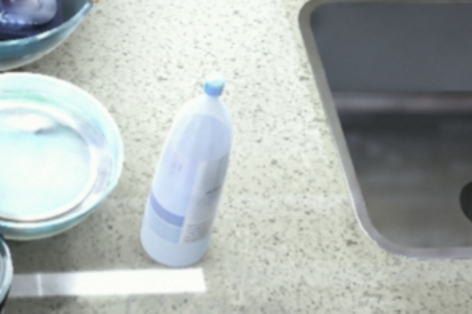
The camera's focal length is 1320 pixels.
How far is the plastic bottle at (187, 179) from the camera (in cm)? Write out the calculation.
Real size ~ 6.9 cm
Edge pixels: (155, 170), (223, 189)
Size in the image = sqrt((223 - 155)**2 + (189 - 170)**2) = 71 px
Distance from the camera = focal length * real size / size in the image = 1320 * 6.9 / 71 = 128.3 cm
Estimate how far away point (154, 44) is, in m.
1.58
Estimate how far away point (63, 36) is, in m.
1.46
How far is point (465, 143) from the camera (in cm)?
178.3
